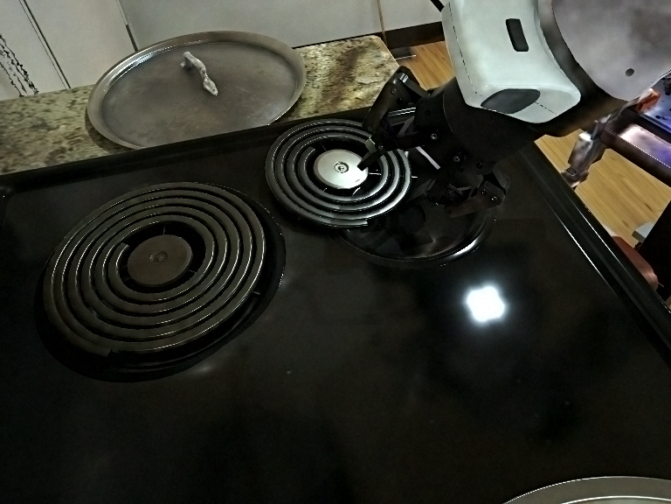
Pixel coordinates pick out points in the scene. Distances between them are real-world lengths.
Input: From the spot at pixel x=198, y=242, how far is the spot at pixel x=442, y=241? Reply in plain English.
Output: Straight-line distance, the spot at pixel x=198, y=242 to the spot at pixel x=442, y=241: 24.1cm.
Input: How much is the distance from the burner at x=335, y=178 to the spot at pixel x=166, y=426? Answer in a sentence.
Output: The Euclidean distance from the burner at x=335, y=178 to the spot at pixel x=166, y=426 measures 26.9cm.
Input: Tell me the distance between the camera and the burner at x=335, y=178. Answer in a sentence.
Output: The photo places the burner at x=335, y=178 at a depth of 48.2cm.
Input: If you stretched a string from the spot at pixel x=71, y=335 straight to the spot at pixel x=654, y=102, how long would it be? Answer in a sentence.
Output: The segment joining the spot at pixel x=71, y=335 and the spot at pixel x=654, y=102 has a length of 68.8cm.
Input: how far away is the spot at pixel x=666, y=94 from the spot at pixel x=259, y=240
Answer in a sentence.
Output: Measured in 3D, the distance from the spot at pixel x=259, y=240 to the spot at pixel x=666, y=94 is 55.6cm.
